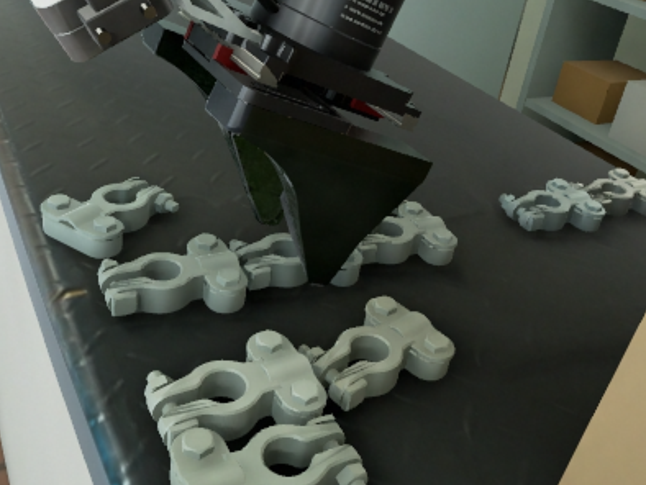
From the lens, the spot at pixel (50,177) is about 16.2 inches away.
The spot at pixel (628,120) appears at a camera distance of 78.4 inches.
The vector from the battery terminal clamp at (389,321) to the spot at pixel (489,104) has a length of 15.2 inches.
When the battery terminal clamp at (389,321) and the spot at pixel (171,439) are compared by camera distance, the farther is the battery terminal clamp at (389,321).
